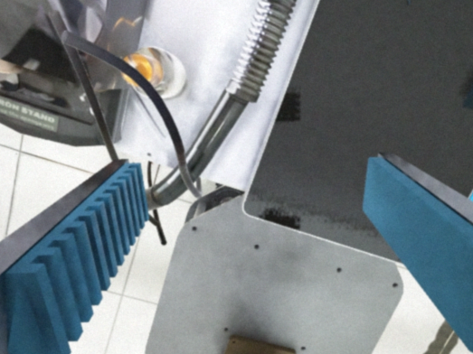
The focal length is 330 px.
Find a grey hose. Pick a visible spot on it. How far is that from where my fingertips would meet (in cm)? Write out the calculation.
Where the fingertips would meet: pixel (254, 186), depth ~ 8.9 cm
Grey hose: pixel (229, 107), depth ~ 21.0 cm
Forward = object depth - fingertip depth = 21.0 - 8.9 = 12.1 cm
Right of the fingertips ~ -1.6 cm
Down from the fingertips ~ -5.1 cm
Distance = sqrt(forward**2 + right**2 + down**2) = sqrt(12.1**2 + (-1.6)**2 + (-5.1)**2) = 13.2 cm
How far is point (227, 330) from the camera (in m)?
0.783
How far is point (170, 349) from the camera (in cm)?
79.1
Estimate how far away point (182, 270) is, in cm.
72.8
